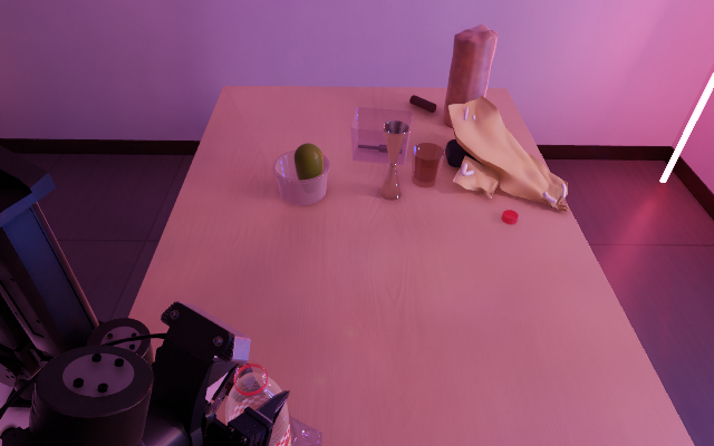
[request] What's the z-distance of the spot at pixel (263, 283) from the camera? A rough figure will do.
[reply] 0.85 meters
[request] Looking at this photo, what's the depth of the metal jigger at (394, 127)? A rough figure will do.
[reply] 0.96 meters
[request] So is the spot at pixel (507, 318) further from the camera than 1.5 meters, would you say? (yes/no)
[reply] No
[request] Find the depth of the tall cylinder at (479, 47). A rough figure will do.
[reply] 1.10 meters
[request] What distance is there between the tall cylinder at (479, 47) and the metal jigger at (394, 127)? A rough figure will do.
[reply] 0.32 meters
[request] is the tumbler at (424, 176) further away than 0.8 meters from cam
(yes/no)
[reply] Yes
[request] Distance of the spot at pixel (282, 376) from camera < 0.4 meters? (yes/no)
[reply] No
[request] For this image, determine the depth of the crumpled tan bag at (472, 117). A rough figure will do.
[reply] 1.10 meters
